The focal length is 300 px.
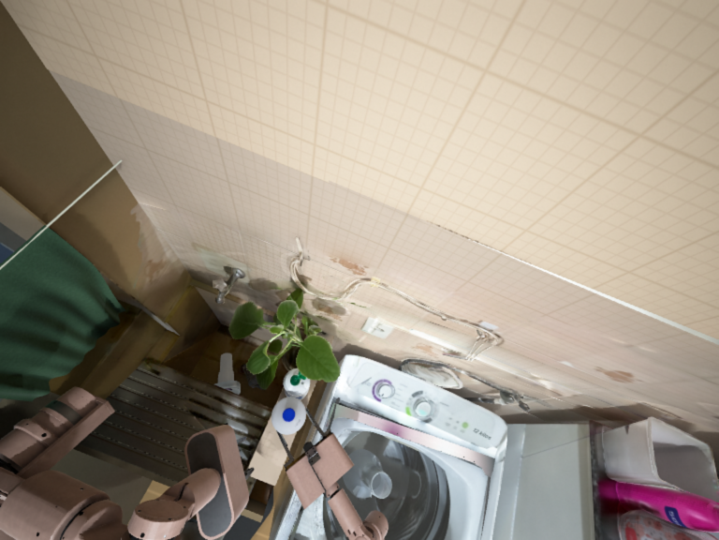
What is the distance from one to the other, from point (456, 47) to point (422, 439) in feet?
3.546

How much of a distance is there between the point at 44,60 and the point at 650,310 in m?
1.008

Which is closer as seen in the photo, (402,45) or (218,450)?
(402,45)

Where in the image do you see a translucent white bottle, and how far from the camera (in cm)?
(283, 426), 75.8 cm

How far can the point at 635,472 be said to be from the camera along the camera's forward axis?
0.706 m

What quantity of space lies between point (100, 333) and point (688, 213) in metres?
1.090

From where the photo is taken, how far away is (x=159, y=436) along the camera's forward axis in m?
0.914

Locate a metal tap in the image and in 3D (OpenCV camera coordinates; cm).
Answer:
[219,299], at (-39.4, 8.3, 85.0)

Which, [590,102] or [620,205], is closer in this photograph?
[590,102]

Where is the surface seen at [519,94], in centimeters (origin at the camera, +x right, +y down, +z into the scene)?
(15.4, -17.0, 29.2)

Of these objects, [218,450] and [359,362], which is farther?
[359,362]

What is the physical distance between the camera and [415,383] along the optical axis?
106.3cm

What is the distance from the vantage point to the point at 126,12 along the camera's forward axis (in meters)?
0.348

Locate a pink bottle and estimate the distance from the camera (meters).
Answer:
[654,499], 0.675 meters

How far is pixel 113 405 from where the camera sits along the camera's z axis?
0.940 m

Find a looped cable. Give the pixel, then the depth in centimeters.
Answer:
[481,329], 67.9 centimeters

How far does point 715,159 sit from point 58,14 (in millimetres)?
751

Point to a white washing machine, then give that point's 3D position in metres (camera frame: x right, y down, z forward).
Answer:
(362, 378), at (0.011, 0.377, 1.052)

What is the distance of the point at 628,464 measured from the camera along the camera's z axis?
727 millimetres

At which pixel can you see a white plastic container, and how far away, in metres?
[637, 459], 0.710 metres

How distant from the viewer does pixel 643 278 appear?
433 mm

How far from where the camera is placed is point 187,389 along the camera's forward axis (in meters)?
1.052

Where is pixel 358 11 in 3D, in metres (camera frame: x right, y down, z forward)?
(-0.001, -0.237, 0.278)
